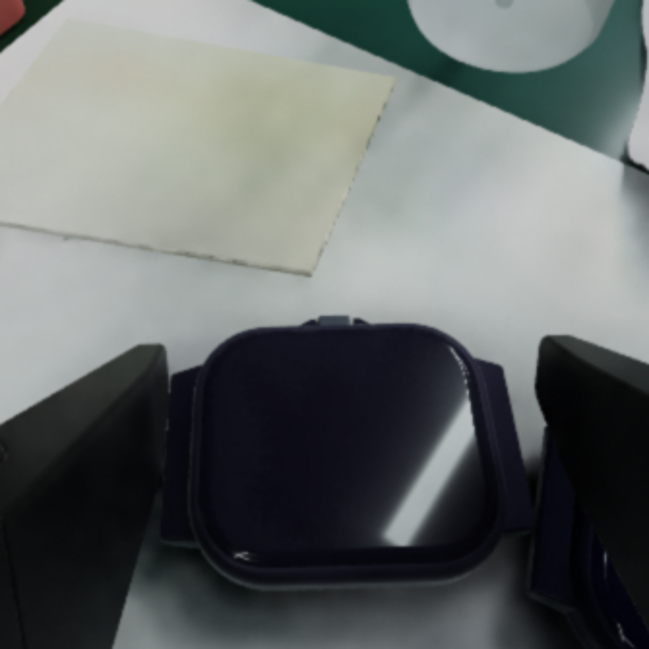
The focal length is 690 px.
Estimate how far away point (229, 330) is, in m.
0.143
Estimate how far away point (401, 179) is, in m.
0.164
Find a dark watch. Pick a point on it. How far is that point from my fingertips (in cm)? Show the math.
Where the fingertips would meet: at (352, 372), depth ≈ 10.8 cm
Dark watch: at (353, 467), depth ≈ 11.2 cm
Ahead = object depth - fingertip depth = 11.2 - 10.8 = 0.4 cm
Right of the fingertips ≈ 0.1 cm
Down from the fingertips ≈ 1.6 cm
Total distance = √(ahead² + right² + down²) = √(0.4² + 0.1² + 1.6²) = 1.7 cm
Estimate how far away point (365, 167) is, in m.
0.167
